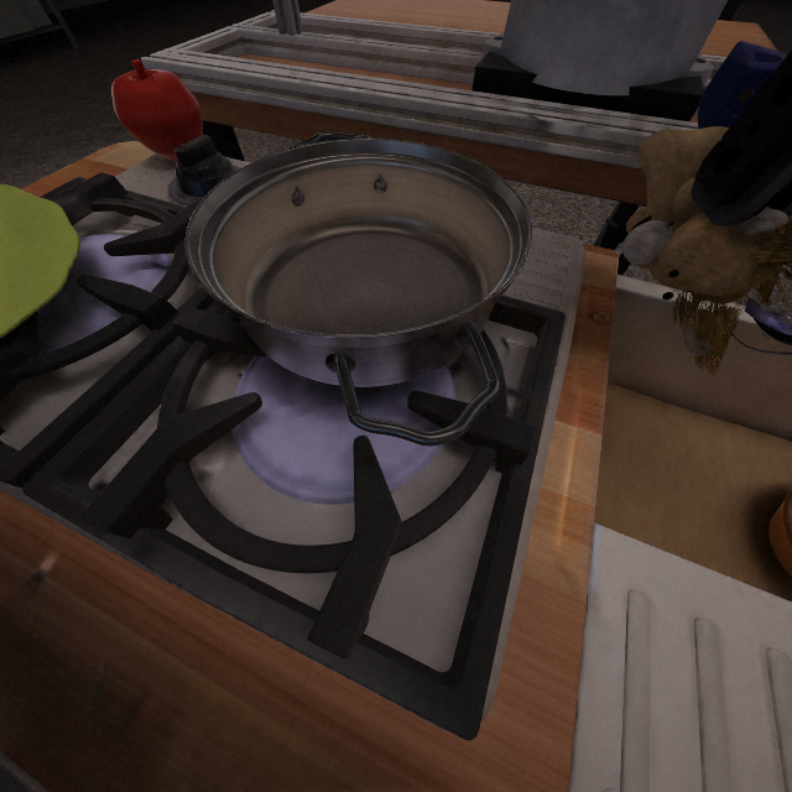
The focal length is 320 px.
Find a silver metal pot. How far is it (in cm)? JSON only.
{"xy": [390, 285], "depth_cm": 12.2}
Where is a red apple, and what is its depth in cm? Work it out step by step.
Position in the image: (165, 98)
Edges: (131, 134), (183, 82)
Apparent size = sqrt((183 - 131)**2 + (134 - 82)**2) = 74 px
Real size ~ 4.4 cm
Depth = focal length * real size / apparent size = 320 * 4.4 / 74 = 19.0 cm
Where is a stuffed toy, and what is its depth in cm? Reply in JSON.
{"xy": [673, 168], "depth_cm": 11.6}
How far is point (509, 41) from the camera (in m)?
0.27
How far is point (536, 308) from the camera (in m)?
0.13
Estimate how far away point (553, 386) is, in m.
0.12
